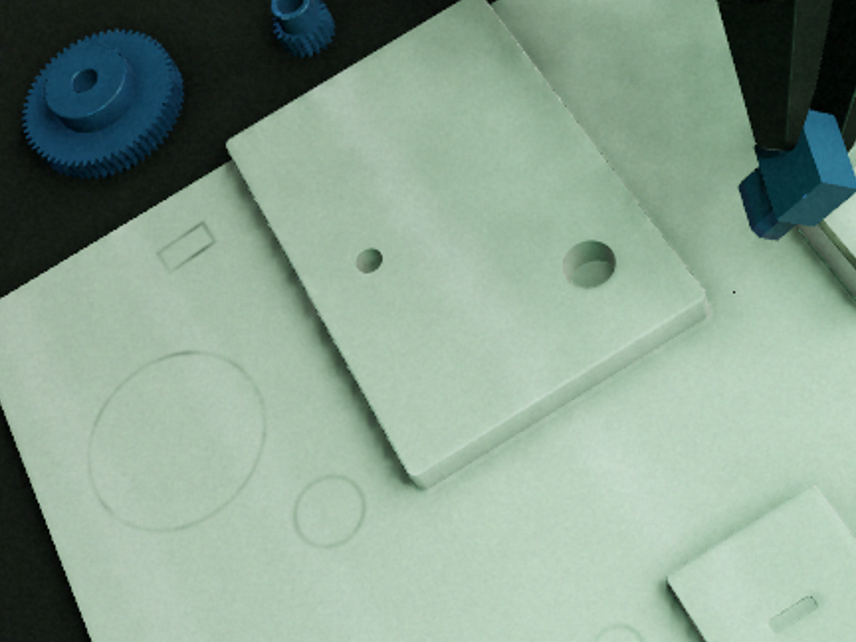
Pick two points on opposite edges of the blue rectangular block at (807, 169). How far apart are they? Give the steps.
True size ≈ 2.8 cm
Endpoints: (745, 212), (843, 146)
Apparent size = √((843 − 745)² + (212 − 146)²) = 118 px
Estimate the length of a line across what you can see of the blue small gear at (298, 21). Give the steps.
True size ≈ 2.2 cm
Endpoints: (275, 33), (326, 7)
Apparent size = √((326 − 275)² + (33 − 7)²) = 57 px
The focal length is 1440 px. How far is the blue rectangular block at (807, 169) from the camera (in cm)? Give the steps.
Depth = focal length × true size ÷ apparent size = 1440 × 2.8 ÷ 118 = 34.2 cm
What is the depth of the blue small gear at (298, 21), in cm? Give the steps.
Depth = focal length × true size ÷ apparent size = 1440 × 2.2 ÷ 57 = 55.6 cm
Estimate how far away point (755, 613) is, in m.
0.394
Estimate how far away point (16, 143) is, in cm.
56.1
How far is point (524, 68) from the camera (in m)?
0.492
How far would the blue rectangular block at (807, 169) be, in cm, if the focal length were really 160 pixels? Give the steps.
Depth = focal length × true size ÷ apparent size = 160 × 2.8 ÷ 118 = 3.8 cm
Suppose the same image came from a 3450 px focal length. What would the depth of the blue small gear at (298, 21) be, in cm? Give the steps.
Depth = focal length × true size ÷ apparent size = 3450 × 2.2 ÷ 57 = 133.2 cm
